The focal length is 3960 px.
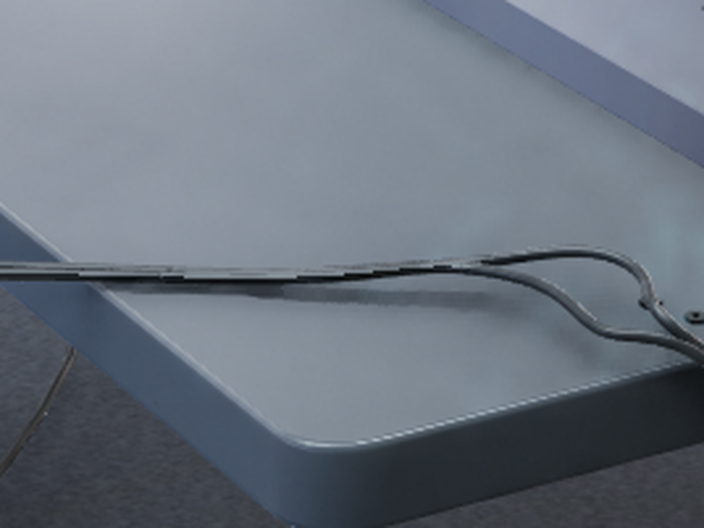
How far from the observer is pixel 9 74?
901mm

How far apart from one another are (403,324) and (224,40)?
0.528ft

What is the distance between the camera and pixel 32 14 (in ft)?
3.07

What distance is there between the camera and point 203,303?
78.8cm

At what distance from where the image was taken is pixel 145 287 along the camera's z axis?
79.4 centimetres

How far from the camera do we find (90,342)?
80.3 centimetres

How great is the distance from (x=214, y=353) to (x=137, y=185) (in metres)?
0.09

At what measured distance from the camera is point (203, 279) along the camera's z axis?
791 millimetres

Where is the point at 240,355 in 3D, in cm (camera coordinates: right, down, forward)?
(-2.2, 1.8, 76.6)

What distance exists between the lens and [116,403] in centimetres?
247.2

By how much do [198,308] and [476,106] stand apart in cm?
12.3

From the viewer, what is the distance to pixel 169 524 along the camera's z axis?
2329 millimetres

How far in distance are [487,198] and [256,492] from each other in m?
0.12

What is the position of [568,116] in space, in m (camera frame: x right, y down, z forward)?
(0.048, -0.033, 0.879)

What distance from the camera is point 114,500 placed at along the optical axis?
2.35m

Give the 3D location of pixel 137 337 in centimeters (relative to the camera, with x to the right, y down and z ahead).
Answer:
(-4.2, 1.5, 78.2)
